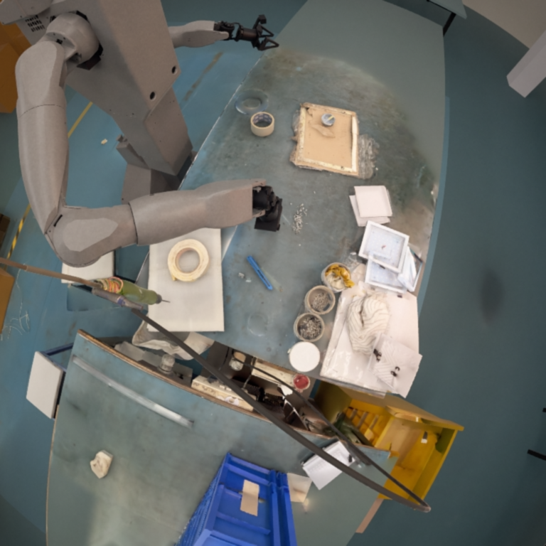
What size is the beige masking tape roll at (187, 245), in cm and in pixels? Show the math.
Real size ≈ 13.7 cm
Edges: (189, 238), (189, 282)
Apparent size = 282 - 238 = 44 px
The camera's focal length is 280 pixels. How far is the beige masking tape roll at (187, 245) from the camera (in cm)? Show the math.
Depth = focal length · real size / apparent size = 280 · 13.7 / 44 = 87.2 cm
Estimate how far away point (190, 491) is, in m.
0.750
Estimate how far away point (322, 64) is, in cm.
107.0
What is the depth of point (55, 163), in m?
0.395
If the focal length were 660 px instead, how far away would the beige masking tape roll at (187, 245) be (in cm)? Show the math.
Depth = focal length · real size / apparent size = 660 · 13.7 / 44 = 205.5 cm
